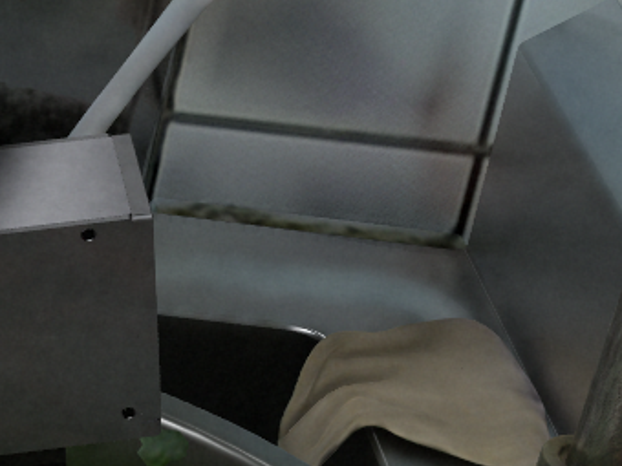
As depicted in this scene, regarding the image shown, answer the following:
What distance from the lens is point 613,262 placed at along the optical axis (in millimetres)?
1532

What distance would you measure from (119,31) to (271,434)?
192 mm

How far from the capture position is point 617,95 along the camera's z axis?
1.604m

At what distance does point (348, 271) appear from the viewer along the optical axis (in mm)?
1668

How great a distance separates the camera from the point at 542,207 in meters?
1.622

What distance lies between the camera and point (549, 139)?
5.318 ft

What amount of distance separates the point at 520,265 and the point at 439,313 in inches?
1.73

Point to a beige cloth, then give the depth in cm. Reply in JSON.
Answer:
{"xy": [414, 393], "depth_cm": 157.7}

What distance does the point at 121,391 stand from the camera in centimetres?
112.2

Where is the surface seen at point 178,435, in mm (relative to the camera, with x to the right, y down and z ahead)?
(-48, 74, 1364)

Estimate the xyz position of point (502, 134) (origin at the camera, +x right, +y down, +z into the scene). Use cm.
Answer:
(8.5, -4.4, 168.3)

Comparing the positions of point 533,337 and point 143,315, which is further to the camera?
point 533,337

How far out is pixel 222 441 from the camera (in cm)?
147.6

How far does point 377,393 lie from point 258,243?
0.129 meters

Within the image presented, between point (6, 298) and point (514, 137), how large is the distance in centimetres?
60.2

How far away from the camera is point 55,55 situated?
1675mm

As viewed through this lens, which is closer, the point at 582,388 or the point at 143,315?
the point at 143,315
